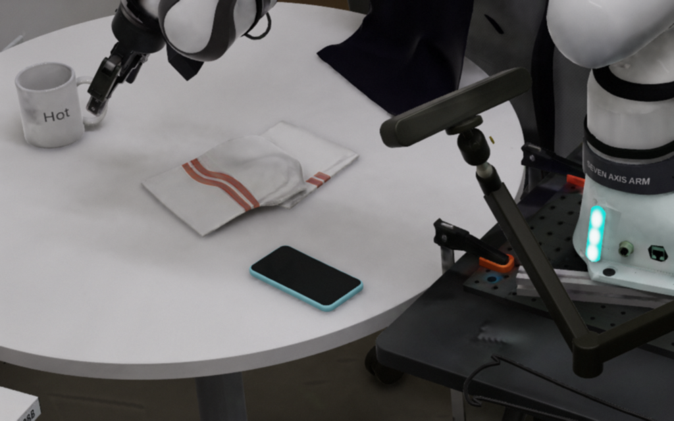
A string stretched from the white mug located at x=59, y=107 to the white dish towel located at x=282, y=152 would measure 1.1 feet.
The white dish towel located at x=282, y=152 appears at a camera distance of 9.6 feet.
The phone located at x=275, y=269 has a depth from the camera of 9.0 feet.
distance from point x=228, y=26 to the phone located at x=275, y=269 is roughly 1.1 feet
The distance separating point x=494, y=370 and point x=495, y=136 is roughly 2.1 feet.
